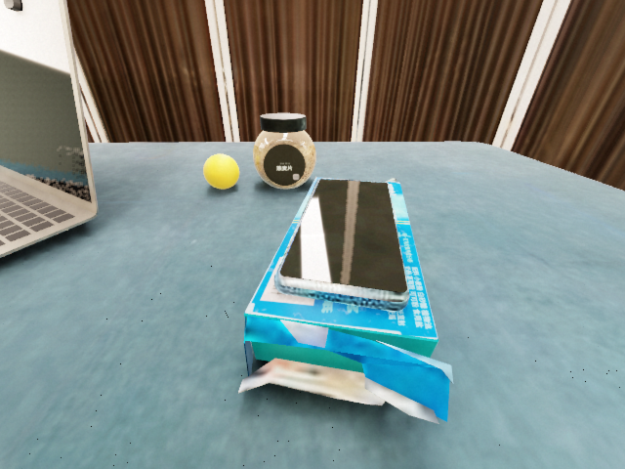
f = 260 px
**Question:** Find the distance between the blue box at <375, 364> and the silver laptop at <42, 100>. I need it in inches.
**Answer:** 15.8 inches.

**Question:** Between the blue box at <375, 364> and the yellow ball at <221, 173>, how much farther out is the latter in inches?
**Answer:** 9.5 inches.

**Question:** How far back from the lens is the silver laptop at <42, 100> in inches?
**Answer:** 10.6 inches.

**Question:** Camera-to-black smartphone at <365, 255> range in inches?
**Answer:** 6.3 inches.

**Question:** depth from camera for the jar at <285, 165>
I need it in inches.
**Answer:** 14.2 inches.

